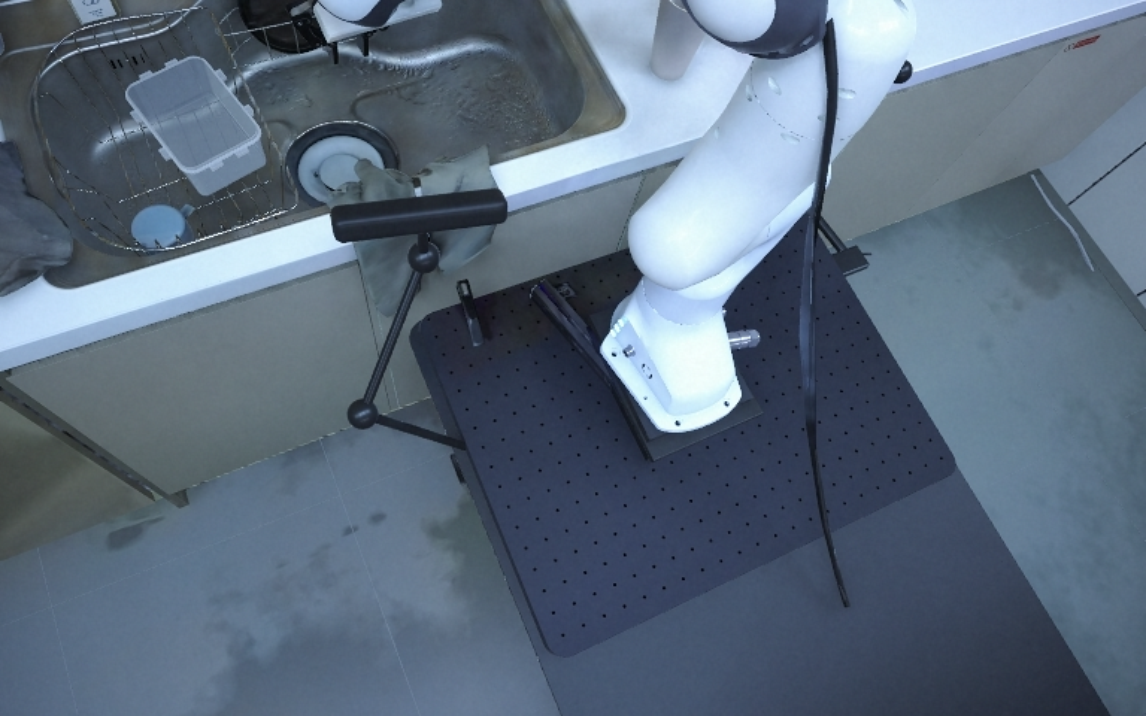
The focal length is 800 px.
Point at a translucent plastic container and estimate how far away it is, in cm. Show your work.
Location: (217, 152)
Opposite edges: (159, 70), (241, 177)
Span in the image = √((241 - 159)² + (177 - 70)²) = 135 px
Real span ≈ 19.2 cm
Depth = focal length · real span / span in the image = 800 · 19.2 / 135 = 113.8 cm
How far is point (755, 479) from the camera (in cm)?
114.9
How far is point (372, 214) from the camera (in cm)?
77.1
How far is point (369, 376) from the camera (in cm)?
153.1
